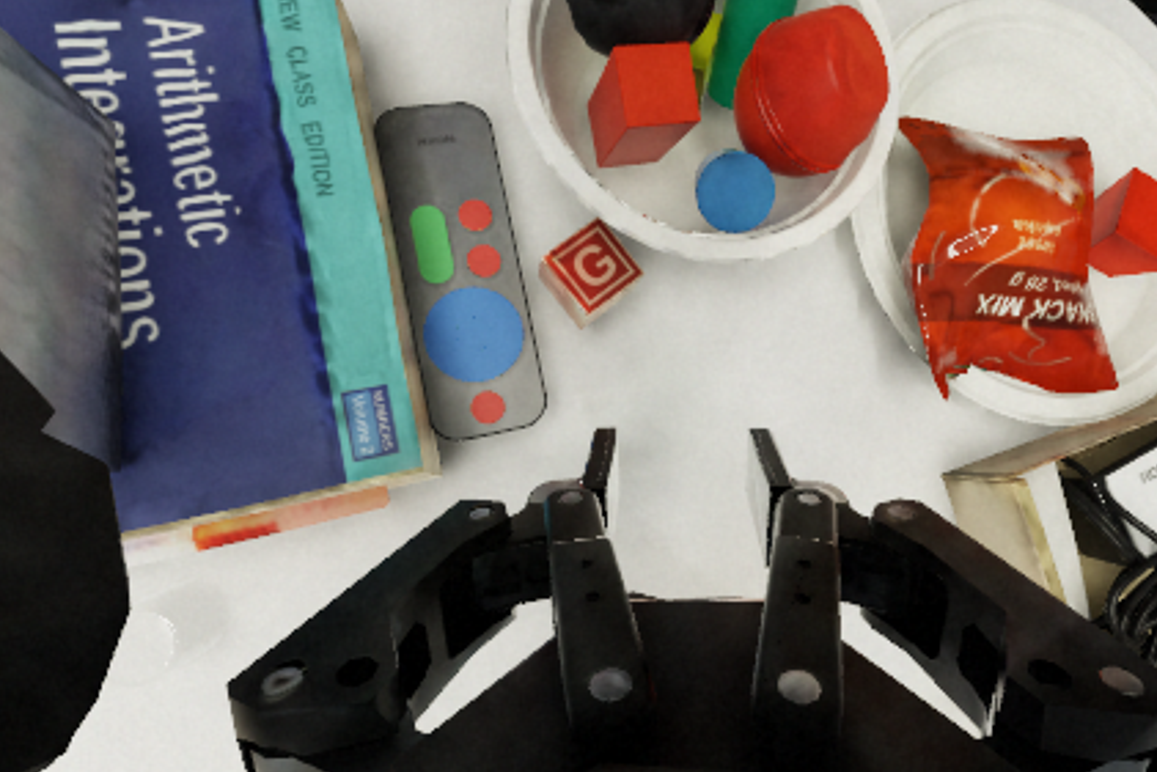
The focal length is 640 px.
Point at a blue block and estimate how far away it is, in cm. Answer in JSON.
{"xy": [724, 179], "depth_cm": 23.6}
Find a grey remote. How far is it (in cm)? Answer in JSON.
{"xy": [457, 215], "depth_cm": 26.2}
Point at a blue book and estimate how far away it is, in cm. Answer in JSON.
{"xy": [292, 196], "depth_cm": 21.6}
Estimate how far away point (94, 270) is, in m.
0.188
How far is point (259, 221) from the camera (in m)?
0.212
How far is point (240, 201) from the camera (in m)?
0.212
